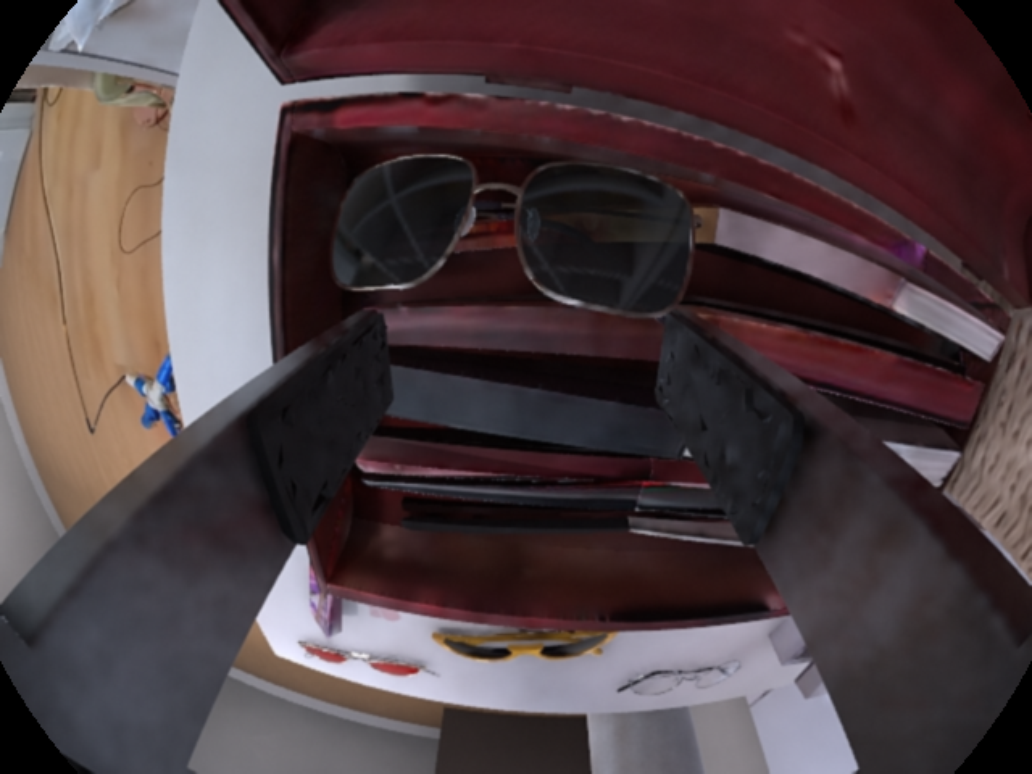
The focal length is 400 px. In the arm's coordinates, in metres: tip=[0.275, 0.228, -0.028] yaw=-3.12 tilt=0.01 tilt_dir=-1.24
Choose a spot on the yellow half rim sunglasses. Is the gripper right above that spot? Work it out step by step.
Yellow half rim sunglasses: at (532, 649)
Spot straight below the gripper: (525, 311)
Error right in the picture ≈ 0.007 m
Error up in the picture ≈ -0.248 m
Picture right, in the arm's axes = (cos(yaw), sin(yaw)) = (cos(-3.12), sin(-3.12)) = (-1.000, -0.022)
Picture up, in the arm's axes = (-sin(yaw), cos(yaw)) = (0.022, -1.000)
Move = error right × picture right + error up × picture up = 0.007 × (-1.000, -0.022) + (-0.248) × (0.022, -1.000) = (-0.012, 0.248) m
Goal = tip + move = (0.275, 0.228) + (-0.012, 0.248) = (0.263, 0.476) m
Length of the move = √((-0.012)² + 0.248²) = 0.248 m
Lined up (within 0.02 m)? 0.248 ≥ 0.02, so no
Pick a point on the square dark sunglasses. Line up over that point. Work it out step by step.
Square dark sunglasses: at (576, 239)
Spot straight below the gripper: (525, 311)
Error right in the picture ≈ 0.016 m
Error up in the picture ≈ 0.025 m
Picture right, in the arm's axes = (cos(yaw), sin(yaw)) = (cos(-3.12), sin(-3.12)) = (-1.000, -0.022)
Picture up, in the arm's axes = (-sin(yaw), cos(yaw)) = (0.022, -1.000)
Move = error right × picture right + error up × picture up = 0.016 × (-1.000, -0.022) + 0.025 × (0.022, -1.000) = (-0.015, -0.025) m
Goal = tip + move = (0.275, 0.228) + (-0.015, -0.025) = (0.260, 0.203) m
Length of the move = √((-0.015)² + (-0.025)²) = 0.029 m
Lined up before moving (within 0.02 m)? 0.029 ≥ 0.02, so no
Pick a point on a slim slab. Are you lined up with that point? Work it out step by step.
Slim slab: at (802, 245)
Spot straight below the gripper: (525, 311)
Error right in the picture ≈ 0.112 m
Error up in the picture ≈ 0.031 m
Picture right, in the arm's axes = (cos(yaw), sin(yaw)) = (cos(-3.12), sin(-3.12)) = (-1.000, -0.022)
Picture up, in the arm's axes = (-sin(yaw), cos(yaw)) = (0.022, -1.000)
Move = error right × picture right + error up × picture up = 0.112 × (-1.000, -0.022) + 0.031 × (0.022, -1.000) = (-0.111, -0.033) m
Goal = tip + move = (0.275, 0.228) + (-0.111, -0.033) = (0.164, 0.195) m
Length of the move = √((-0.111)² + (-0.033)²) = 0.116 m
Lined up (within 0.02 m)? 0.116 ≥ 0.02, so no
